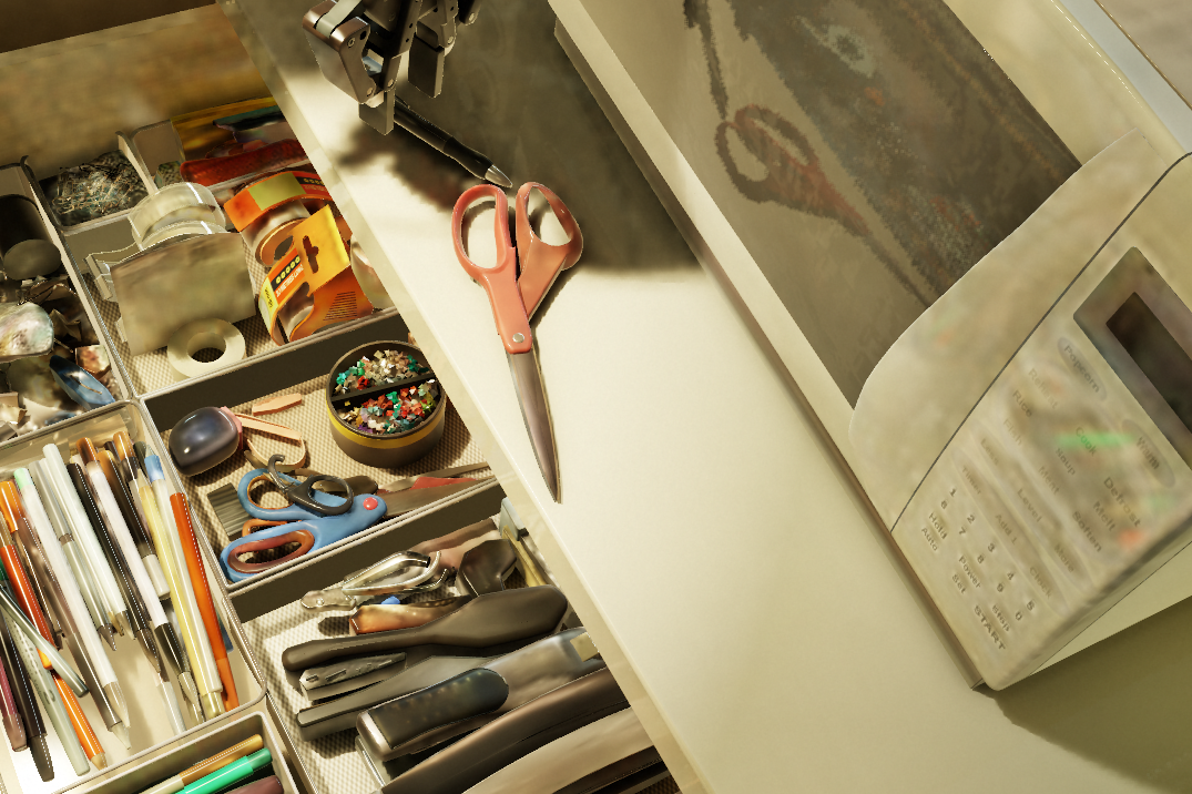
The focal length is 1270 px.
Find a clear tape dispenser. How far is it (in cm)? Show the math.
Position in the image: (204, 283)
Edges: (119, 311), (248, 267)
Size in the image = sqrt((248 - 119)^2 + (311 - 267)^2) = 136 px
Real size ≈ 9.1 cm
Depth = focal length * real size / size in the image = 1270 * 9.1 / 136 = 85.0 cm
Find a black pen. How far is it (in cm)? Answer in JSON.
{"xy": [485, 169], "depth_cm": 76.4}
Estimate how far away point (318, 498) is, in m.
0.847
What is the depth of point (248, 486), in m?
0.848
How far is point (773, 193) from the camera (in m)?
0.648
